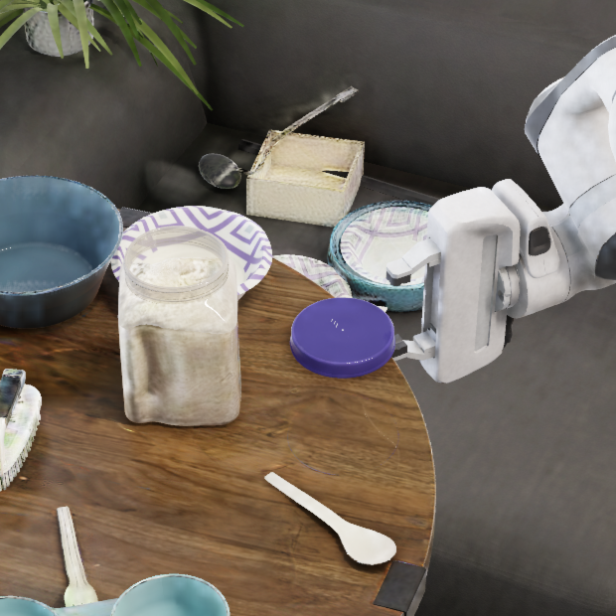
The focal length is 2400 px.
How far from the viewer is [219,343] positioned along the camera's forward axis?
2017 mm

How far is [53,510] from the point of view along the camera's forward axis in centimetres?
200.7

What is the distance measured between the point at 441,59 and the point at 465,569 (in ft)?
2.451

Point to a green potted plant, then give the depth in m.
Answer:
[53, 23], 3.082 m

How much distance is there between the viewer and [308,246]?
129.34 inches

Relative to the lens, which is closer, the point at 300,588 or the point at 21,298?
the point at 300,588

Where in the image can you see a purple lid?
(368, 342)

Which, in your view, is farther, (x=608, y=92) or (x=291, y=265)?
(x=291, y=265)

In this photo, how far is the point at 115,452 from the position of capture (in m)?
2.059

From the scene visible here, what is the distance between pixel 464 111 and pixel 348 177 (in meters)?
0.183

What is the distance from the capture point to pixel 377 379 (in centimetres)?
212.8

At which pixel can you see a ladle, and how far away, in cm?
(212, 166), 336.9 cm

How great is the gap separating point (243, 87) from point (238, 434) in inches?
55.82

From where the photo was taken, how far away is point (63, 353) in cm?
215.8

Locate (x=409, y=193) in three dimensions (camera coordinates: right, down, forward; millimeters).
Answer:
(142, -160, 3362)

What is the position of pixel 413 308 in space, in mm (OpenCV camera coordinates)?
(140, 1, 3169)

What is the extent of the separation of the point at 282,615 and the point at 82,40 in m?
1.247

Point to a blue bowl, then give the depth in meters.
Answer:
[15, 233], 2.265 meters

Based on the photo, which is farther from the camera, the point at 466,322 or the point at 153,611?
the point at 466,322

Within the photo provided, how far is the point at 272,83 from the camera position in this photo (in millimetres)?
3401

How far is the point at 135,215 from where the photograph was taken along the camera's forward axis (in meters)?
2.307
